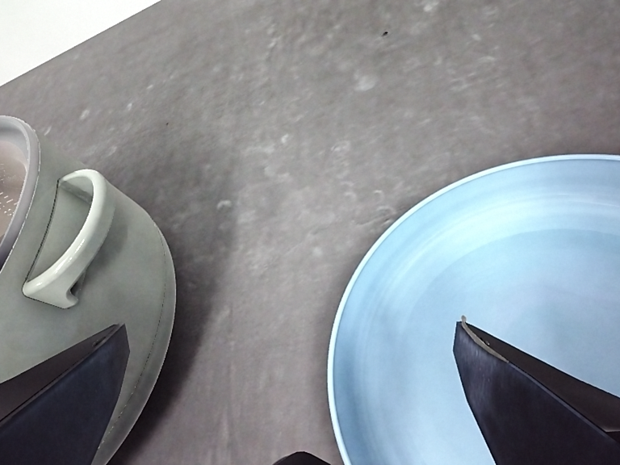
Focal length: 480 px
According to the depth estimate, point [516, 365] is 10.6 cm from the camera.
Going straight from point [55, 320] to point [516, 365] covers 20.2 cm.
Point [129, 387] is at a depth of 25.7 cm.
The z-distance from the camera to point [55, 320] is 22.2 cm.
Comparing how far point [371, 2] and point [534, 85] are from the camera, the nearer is point [534, 85].
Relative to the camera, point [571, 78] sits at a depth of 29.6 cm.
